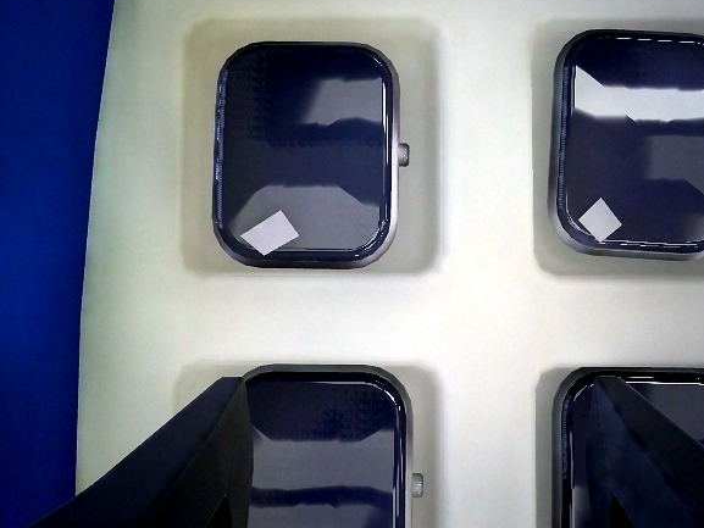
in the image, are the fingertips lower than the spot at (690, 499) no
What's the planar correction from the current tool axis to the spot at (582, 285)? right: 35 mm; down: 29 mm
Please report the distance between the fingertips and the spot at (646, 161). about 103 mm
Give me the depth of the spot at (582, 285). about 196 mm
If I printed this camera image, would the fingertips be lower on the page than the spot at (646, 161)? yes
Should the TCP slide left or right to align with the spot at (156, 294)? left
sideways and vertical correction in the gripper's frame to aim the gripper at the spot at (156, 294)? left: 54 mm; down: 32 mm
